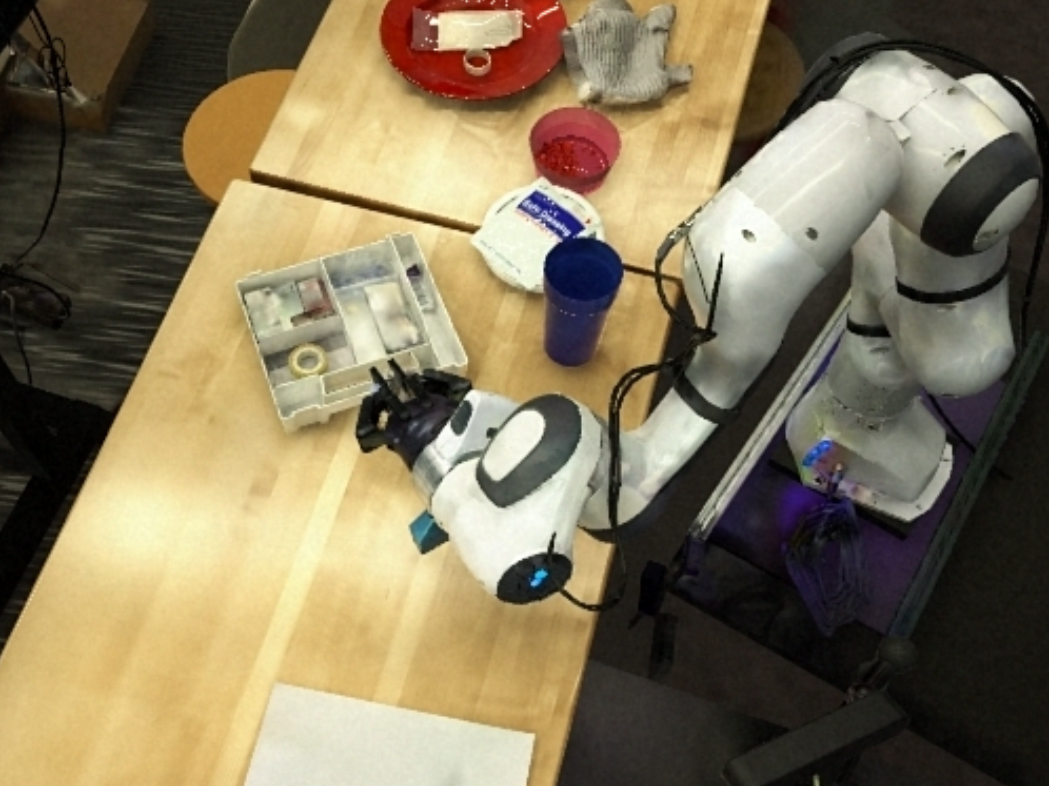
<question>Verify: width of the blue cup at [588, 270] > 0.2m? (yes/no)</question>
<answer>no</answer>
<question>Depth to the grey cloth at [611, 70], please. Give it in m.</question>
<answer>1.52m</answer>
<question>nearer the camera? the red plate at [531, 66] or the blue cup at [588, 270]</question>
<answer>the blue cup</answer>
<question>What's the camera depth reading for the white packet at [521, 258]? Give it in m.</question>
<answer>1.39m</answer>
